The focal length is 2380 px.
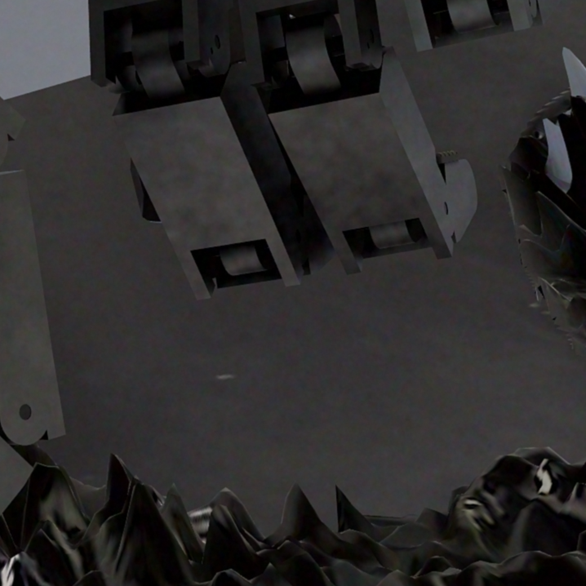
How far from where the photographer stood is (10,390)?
17.50 inches

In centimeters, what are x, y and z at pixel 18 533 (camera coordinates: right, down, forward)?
(-6.2, 5.4, 53.5)

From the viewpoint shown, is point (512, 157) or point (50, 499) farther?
point (512, 157)

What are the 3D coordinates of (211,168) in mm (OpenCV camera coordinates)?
(-17, -26, 501)

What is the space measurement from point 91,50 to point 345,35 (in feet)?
0.174

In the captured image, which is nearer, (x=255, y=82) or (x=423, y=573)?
(x=255, y=82)

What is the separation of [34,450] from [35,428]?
0.321 ft

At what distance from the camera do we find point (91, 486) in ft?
1.833

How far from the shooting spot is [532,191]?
694 millimetres

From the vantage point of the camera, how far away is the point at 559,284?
0.671 meters

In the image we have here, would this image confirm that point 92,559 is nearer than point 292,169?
Yes

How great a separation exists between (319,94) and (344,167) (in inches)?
0.76

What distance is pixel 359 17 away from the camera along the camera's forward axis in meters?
0.484

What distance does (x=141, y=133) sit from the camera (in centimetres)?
49.8

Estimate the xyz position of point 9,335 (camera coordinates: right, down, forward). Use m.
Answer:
(-0.053, 0.008, 0.445)

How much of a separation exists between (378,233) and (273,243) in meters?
0.026

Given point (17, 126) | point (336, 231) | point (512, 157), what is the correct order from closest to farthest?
point (17, 126) < point (336, 231) < point (512, 157)

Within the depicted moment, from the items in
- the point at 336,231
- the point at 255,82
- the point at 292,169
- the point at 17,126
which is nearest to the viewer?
the point at 17,126

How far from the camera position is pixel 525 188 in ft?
2.280

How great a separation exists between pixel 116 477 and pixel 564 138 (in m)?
0.223

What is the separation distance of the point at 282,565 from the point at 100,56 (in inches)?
4.54

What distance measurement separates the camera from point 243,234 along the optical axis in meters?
0.511

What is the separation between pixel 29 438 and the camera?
448 millimetres
